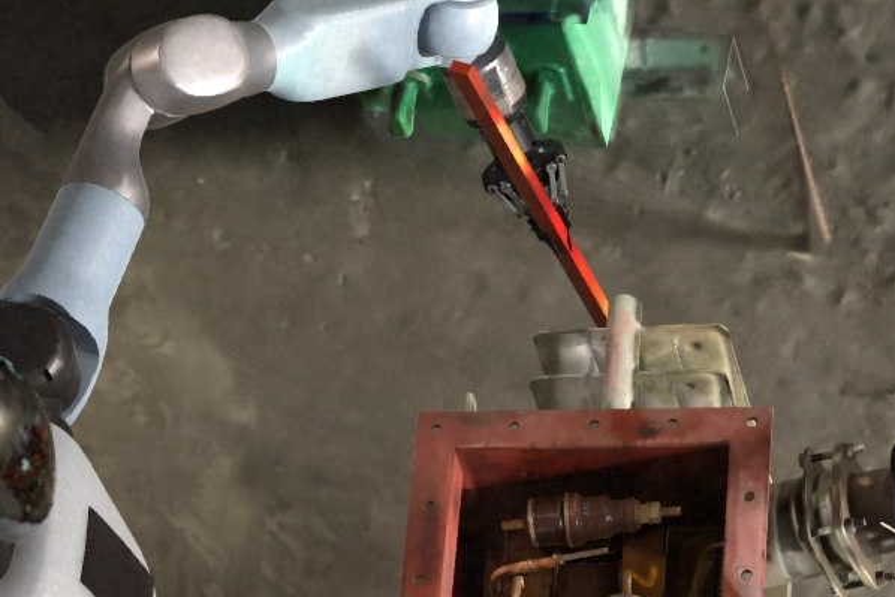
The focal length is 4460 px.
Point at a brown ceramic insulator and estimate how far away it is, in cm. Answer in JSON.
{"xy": [606, 512], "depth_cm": 431.9}
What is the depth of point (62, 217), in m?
4.20
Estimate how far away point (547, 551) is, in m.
4.35
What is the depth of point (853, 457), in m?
4.27
